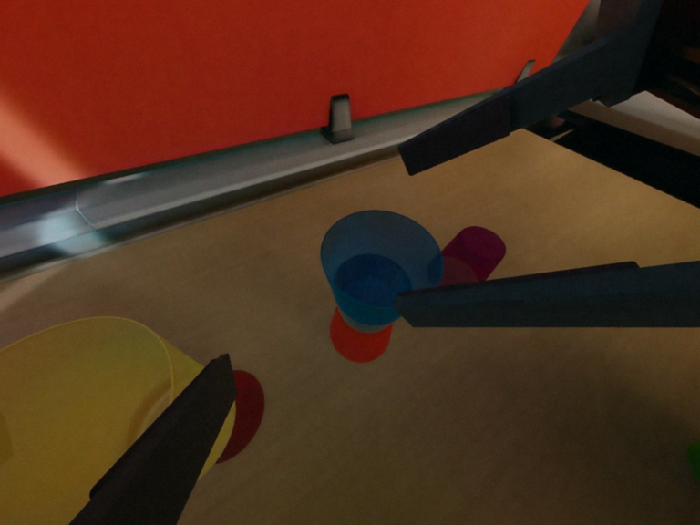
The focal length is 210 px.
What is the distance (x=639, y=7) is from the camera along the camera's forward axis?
0.247 feet

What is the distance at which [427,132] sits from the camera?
0.119 m

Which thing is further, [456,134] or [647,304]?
[456,134]

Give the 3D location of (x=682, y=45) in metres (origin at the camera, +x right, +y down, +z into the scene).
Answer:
(0.116, -0.076, 0.072)

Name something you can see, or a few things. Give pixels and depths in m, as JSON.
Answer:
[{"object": "blue plastic cup", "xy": [380, 250], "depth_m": 0.182}]

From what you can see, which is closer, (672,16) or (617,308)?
(617,308)

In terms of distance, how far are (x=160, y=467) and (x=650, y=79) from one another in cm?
21.7

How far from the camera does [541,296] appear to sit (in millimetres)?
49

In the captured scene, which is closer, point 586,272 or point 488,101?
point 586,272

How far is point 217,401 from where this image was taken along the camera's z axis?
0.260 ft

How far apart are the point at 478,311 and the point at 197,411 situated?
9.3 cm

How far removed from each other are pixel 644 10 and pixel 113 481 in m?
0.209

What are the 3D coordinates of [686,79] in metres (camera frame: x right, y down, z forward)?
(0.123, -0.067, 0.076)

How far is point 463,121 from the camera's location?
0.109m

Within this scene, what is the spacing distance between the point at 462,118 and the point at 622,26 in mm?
59

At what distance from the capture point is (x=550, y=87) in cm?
9.6

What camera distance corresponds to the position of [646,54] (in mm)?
85

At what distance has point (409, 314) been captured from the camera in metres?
0.072
